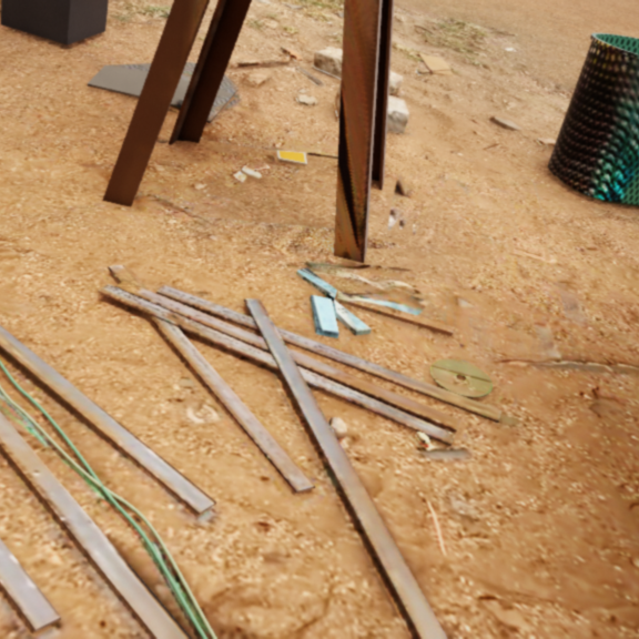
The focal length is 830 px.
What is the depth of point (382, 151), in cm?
119.7
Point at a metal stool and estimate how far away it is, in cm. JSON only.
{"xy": [371, 130], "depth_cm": 94.4}
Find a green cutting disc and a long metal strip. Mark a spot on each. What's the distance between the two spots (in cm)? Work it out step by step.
Green cutting disc: pixel (449, 371), depth ≈ 84.9 cm
Long metal strip: pixel (129, 579), depth ≈ 54.8 cm
Gap in the image plane ≈ 31.9 cm
Depth gap = 84.9 - 54.8 = 30.1 cm
Total distance = sqrt(gap in the image plane^2 + depth gap^2) = sqrt(31.9^2 + 30.1^2) = 43.9 cm
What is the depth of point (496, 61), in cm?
189.3
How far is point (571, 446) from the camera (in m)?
0.78
